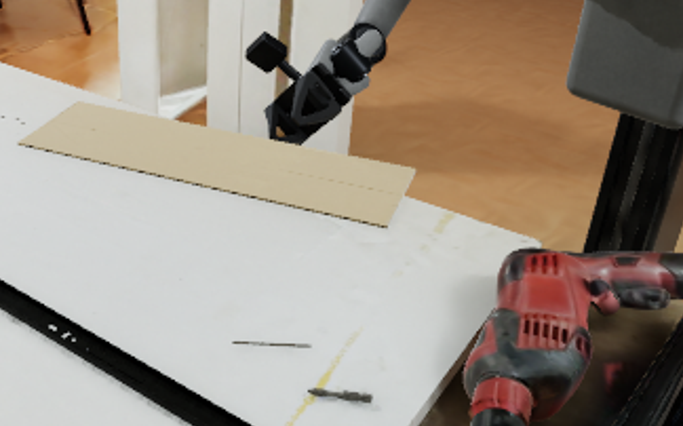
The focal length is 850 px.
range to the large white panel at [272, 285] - 0.786 meters.
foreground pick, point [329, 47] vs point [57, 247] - Point [57, 247].
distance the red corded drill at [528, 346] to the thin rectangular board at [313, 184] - 0.350 meters.
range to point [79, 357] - 0.675 meters.
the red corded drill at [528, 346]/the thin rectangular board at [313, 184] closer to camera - The red corded drill.
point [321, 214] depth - 0.903 meters.
